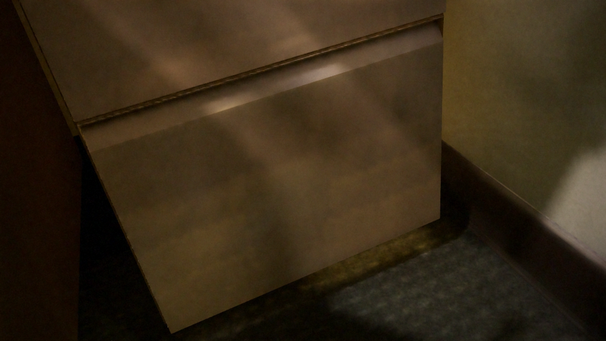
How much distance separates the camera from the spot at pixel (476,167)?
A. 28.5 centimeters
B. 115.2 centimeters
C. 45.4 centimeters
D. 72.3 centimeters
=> D
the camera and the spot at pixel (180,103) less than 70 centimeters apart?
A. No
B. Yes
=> B
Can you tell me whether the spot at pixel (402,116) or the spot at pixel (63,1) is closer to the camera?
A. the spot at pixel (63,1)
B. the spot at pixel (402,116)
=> A
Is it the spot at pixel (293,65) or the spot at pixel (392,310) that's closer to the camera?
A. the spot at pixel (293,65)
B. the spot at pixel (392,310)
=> A
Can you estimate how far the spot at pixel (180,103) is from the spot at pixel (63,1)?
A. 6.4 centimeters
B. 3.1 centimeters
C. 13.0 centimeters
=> C
